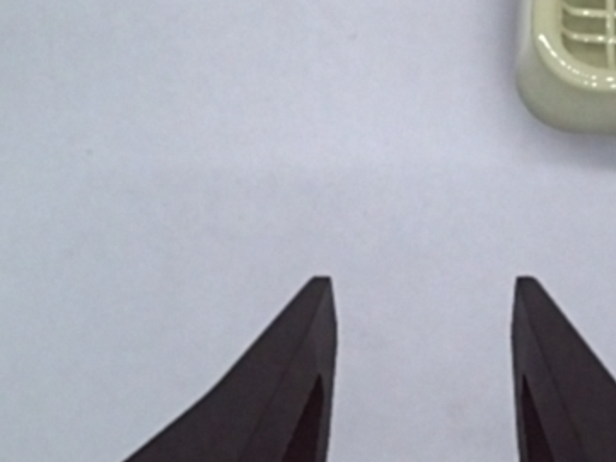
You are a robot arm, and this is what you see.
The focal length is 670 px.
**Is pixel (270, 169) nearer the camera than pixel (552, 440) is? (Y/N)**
N

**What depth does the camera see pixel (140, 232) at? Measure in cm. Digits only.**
22.8

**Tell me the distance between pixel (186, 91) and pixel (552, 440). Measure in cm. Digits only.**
18.8

